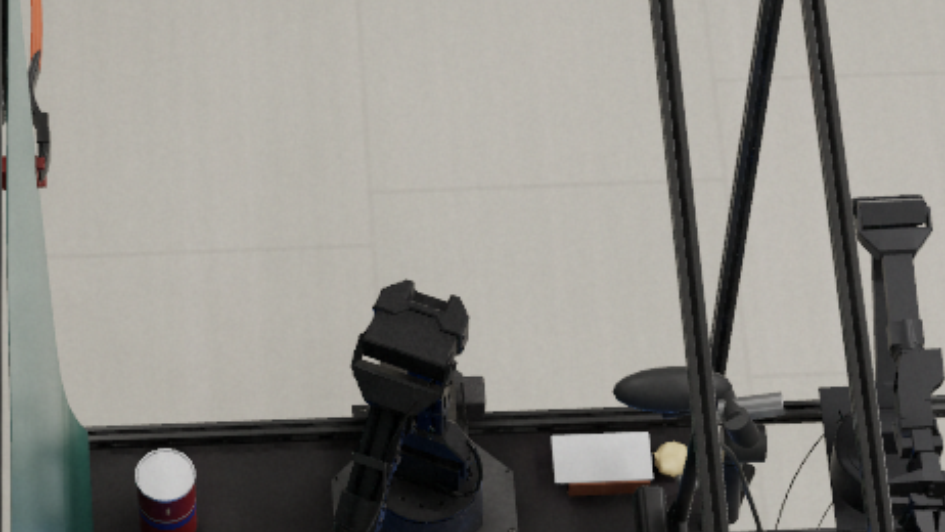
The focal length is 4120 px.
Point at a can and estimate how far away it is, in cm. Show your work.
Location: (162, 500)
Edges: (137, 498), (196, 498)
Apparent size = 196 - 137 = 59 px
True size ≈ 6.5 cm
Depth = focal length × true size / apparent size = 4120 × 6.5 / 59 = 453.9 cm
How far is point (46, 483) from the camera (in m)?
4.134
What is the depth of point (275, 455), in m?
4.676
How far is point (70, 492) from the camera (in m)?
4.543
